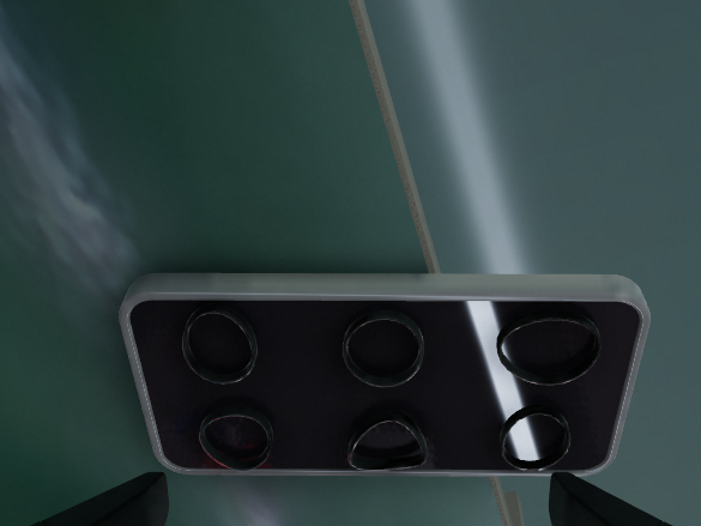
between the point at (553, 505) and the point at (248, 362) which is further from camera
point at (248, 362)
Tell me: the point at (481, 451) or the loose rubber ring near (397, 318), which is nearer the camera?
loose rubber ring near (397, 318)
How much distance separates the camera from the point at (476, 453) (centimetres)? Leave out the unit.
27.1
